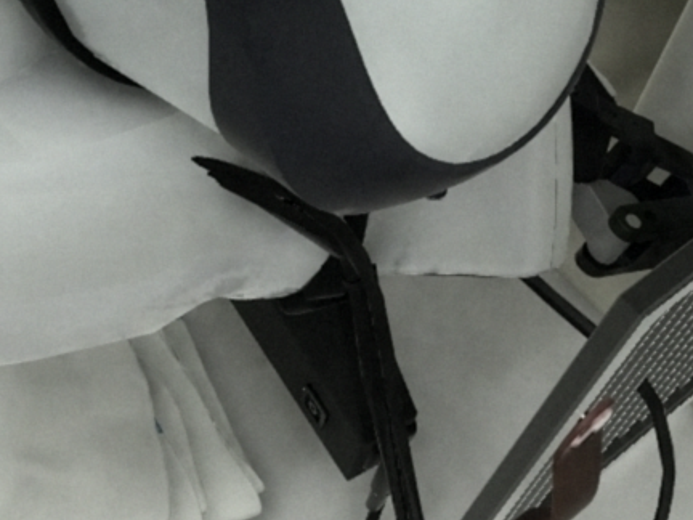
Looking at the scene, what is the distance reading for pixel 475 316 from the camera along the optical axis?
693 mm

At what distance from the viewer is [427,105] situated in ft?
1.149

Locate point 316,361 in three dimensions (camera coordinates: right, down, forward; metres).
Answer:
(-0.009, 0.033, 0.566)

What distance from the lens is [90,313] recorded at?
1.427 ft

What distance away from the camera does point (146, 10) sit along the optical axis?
0.364 m

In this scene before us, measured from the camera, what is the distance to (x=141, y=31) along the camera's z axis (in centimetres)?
37.1

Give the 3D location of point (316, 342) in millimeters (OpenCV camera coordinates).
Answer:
(-9, 27, 565)

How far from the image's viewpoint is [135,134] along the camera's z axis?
429mm

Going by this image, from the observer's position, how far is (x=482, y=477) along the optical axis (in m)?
0.654

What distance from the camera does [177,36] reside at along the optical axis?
360 mm

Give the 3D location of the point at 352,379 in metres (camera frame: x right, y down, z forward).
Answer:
(0.002, 0.038, 0.558)

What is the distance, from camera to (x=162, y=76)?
14.89 inches
